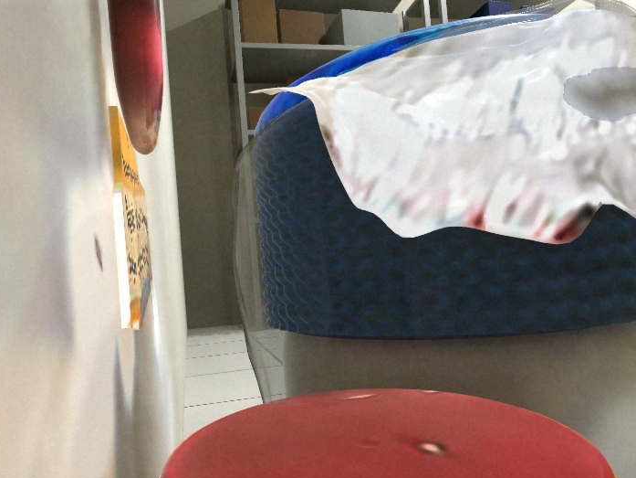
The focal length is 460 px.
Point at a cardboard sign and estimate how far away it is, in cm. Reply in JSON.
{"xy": [133, 236], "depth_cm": 22.7}
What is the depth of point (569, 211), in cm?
13.7
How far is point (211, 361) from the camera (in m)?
1.431
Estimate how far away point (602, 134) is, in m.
0.153
